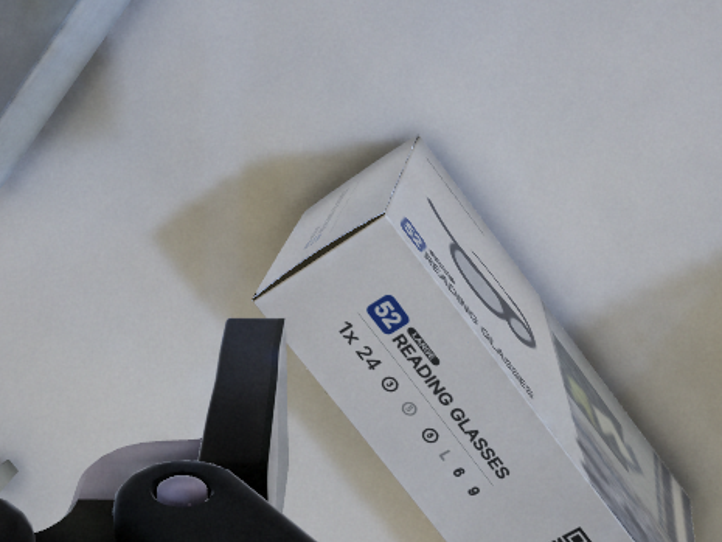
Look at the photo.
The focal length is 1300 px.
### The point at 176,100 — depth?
47 cm

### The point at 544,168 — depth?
45 cm

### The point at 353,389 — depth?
41 cm

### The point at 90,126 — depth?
48 cm

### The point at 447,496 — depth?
42 cm

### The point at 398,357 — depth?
40 cm

